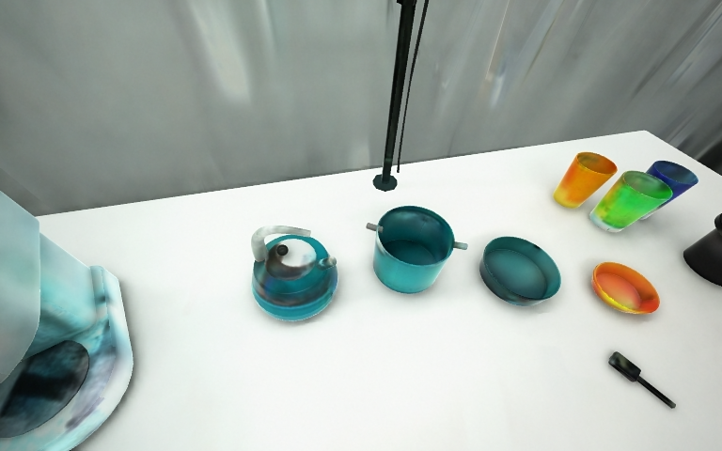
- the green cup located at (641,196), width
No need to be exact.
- 0.07 m
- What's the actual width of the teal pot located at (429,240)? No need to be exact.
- 0.13 m
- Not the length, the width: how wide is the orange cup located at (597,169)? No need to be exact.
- 0.06 m
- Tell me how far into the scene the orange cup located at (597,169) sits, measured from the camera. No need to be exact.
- 0.51 m
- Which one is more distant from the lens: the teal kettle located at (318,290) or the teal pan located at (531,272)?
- The teal pan
